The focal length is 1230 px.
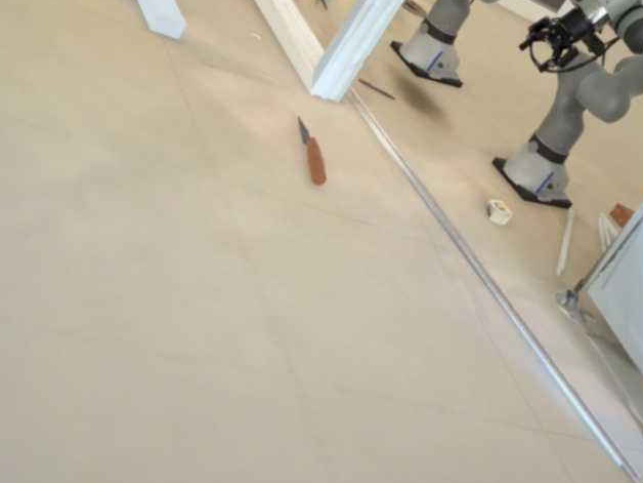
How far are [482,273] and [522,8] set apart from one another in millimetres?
2474

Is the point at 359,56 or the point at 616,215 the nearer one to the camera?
the point at 359,56

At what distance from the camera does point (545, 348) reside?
275.3cm

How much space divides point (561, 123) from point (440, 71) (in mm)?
619

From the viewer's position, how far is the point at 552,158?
3408 millimetres

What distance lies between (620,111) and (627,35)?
267mm

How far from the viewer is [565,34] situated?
10.034 ft

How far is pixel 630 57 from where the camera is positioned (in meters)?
3.385

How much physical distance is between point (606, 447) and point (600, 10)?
1105 mm

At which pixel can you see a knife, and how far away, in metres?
[313, 166], 2.816 metres

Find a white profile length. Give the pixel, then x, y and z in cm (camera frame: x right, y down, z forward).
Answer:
(164, 3), at (-39.3, -59.4, 308.1)

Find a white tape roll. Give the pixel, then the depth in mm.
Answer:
(489, 210), 3197 mm

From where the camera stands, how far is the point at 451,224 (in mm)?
3033

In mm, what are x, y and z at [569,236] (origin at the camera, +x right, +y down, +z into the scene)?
(683, -14, 3385)

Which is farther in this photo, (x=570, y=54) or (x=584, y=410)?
(x=570, y=54)

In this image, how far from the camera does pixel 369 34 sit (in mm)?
3176

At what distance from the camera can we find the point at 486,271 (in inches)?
114.92

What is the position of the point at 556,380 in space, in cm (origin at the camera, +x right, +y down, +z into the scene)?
(51.0, 30.2, 266.8)

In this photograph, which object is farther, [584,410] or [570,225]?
[570,225]

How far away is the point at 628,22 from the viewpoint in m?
3.066
